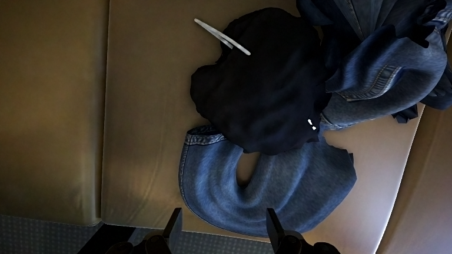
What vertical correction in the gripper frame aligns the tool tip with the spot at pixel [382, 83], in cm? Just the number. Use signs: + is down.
-12

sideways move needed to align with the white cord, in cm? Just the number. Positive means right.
-3

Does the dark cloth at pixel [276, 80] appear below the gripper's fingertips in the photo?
nope

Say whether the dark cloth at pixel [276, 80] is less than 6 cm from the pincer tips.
nope

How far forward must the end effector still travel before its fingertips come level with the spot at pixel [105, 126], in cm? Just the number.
15

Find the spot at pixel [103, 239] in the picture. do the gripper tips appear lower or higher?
higher

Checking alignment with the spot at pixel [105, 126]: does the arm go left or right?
left

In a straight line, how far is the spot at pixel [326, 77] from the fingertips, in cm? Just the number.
20

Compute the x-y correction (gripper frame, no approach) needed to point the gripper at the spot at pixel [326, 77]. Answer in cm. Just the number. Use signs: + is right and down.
(13, -14)

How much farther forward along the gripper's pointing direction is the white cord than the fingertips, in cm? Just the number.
9

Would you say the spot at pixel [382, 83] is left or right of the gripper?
right

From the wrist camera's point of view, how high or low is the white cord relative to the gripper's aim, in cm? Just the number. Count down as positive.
-21

